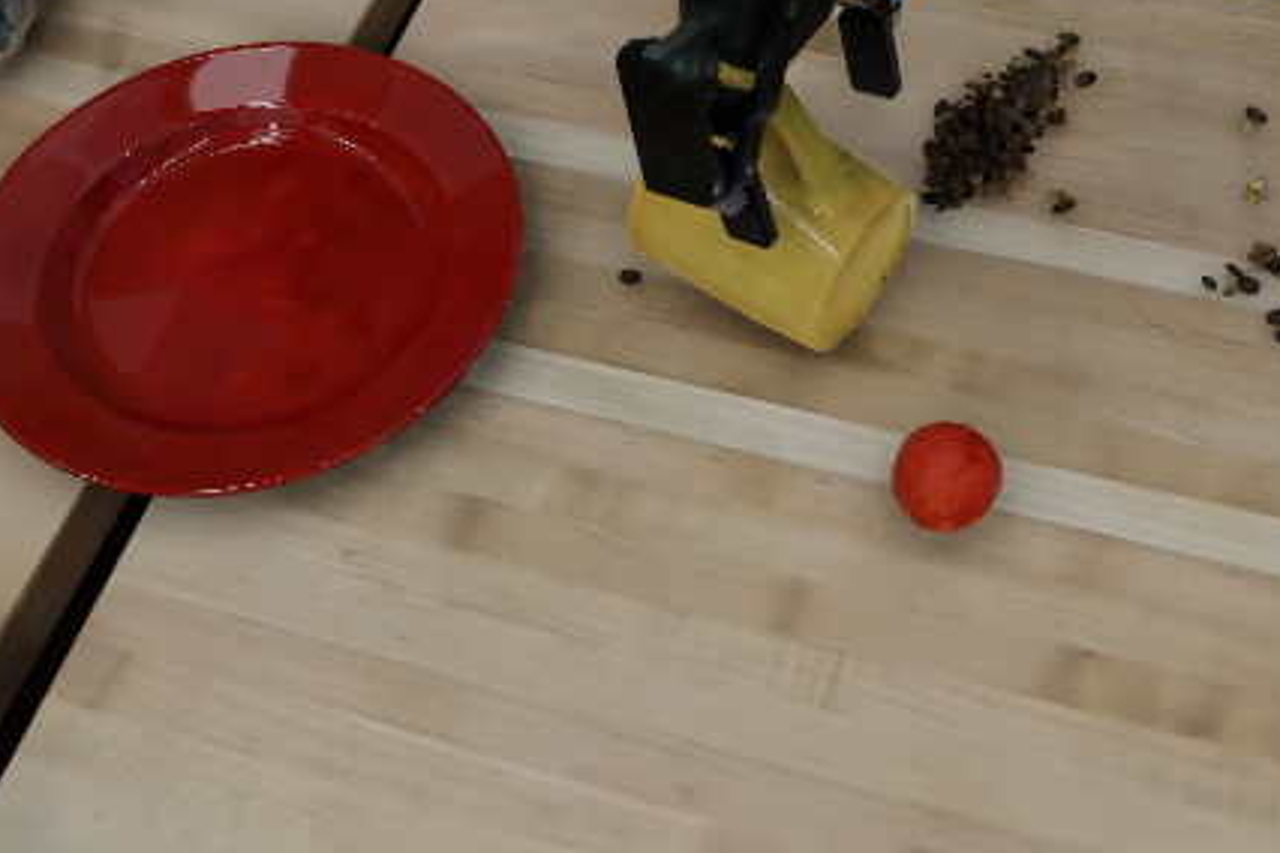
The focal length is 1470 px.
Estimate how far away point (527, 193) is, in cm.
71.7
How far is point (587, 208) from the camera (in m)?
0.71
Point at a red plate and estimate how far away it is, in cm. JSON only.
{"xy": [205, 259], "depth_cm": 69.6}
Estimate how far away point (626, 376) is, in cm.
66.0
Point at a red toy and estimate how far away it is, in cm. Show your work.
Pixel: (960, 467)
Edge pixels: (906, 516), (985, 437)
Size in pixels = √((985 - 906)² + (516 - 437)²) = 112 px
True size ≈ 4.5 cm
Depth = focal length · true size / size in pixels = 1470 · 4.5 / 112 = 59.1 cm
